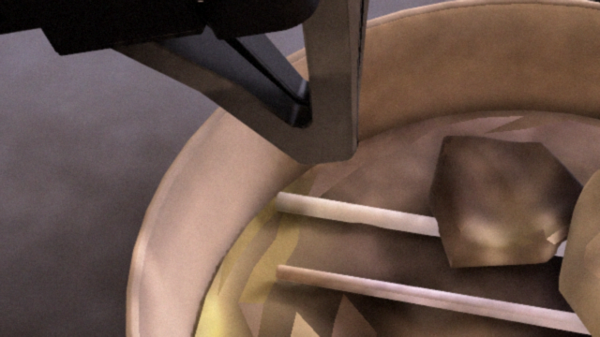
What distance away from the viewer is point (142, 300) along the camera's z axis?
38.5 cm

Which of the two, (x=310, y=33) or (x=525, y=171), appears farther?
(x=525, y=171)

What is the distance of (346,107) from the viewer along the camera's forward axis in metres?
0.33

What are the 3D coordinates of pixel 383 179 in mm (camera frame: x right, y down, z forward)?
(26, 3, 452)

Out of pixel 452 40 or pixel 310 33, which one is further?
pixel 452 40

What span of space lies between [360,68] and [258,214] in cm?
12.0

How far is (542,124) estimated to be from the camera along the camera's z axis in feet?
1.51

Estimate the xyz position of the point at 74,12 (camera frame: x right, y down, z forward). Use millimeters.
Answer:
(-41, -28, 265)

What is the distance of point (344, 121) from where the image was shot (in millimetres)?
334

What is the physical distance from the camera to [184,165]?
41.2cm

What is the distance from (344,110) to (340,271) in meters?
0.11

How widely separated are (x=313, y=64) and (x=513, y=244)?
129 mm

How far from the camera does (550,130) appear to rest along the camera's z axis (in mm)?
459

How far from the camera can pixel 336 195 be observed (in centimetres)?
45.2

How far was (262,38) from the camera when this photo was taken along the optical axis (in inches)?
13.47

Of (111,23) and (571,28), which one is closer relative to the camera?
(111,23)

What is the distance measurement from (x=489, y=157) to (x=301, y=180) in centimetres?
6.0
